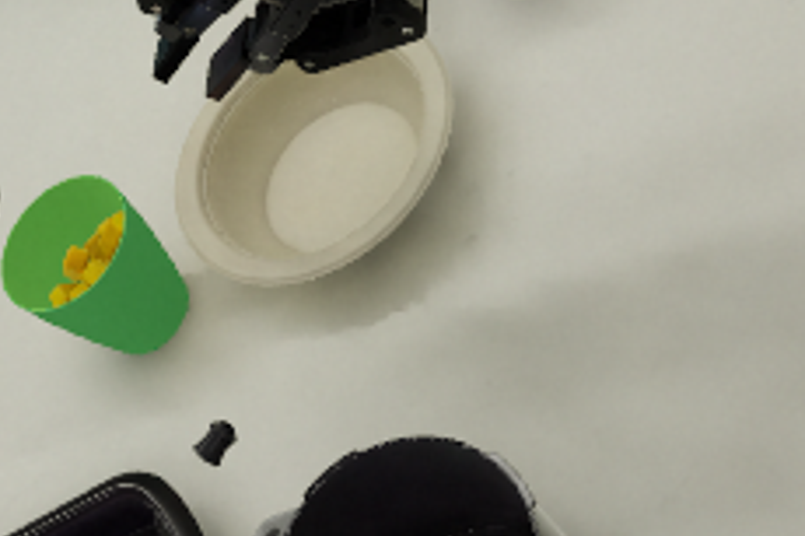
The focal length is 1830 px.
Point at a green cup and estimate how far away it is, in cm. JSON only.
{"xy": [138, 292], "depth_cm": 91.6}
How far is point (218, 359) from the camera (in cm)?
93.5
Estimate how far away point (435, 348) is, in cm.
86.6
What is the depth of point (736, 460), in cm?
75.6
